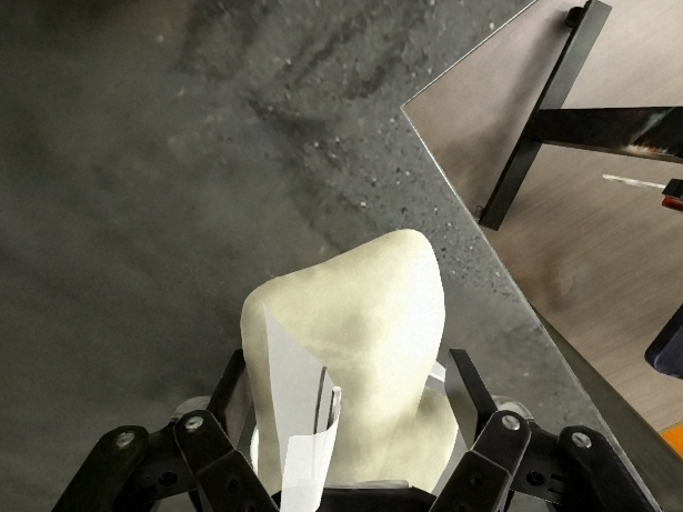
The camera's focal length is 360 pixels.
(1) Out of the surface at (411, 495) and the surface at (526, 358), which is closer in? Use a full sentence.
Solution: Of the surface at (411, 495) and the surface at (526, 358), the one in front from the camera's view is the surface at (411, 495).
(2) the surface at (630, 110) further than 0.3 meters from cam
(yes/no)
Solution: yes
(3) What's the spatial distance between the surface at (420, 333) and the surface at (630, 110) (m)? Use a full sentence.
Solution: From the surface at (420, 333) to the surface at (630, 110) it is 0.770 meters.
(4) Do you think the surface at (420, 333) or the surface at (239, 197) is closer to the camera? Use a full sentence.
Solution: When the surface at (420, 333) and the surface at (239, 197) are compared by distance to the camera, the closer is the surface at (420, 333).
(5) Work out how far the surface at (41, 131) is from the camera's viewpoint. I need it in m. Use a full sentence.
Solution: Seen from the camera, the surface at (41, 131) lies at a depth of 0.240 meters.
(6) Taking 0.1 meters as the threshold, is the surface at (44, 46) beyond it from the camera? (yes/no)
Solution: yes
